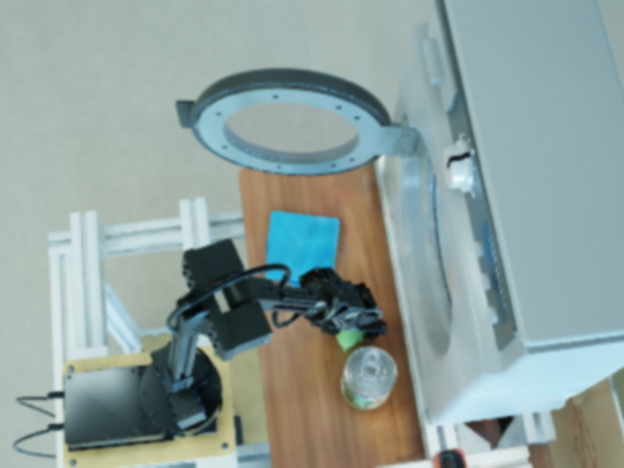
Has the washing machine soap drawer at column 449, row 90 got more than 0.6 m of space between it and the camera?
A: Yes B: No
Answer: A
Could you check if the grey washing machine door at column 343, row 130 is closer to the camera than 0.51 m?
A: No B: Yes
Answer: A
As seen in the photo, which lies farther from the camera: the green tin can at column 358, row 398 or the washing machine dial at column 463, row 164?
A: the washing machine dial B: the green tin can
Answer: B
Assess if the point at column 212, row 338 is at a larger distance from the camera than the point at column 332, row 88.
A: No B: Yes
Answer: A
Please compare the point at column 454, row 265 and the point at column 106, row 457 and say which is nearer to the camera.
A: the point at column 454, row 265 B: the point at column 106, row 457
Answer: A
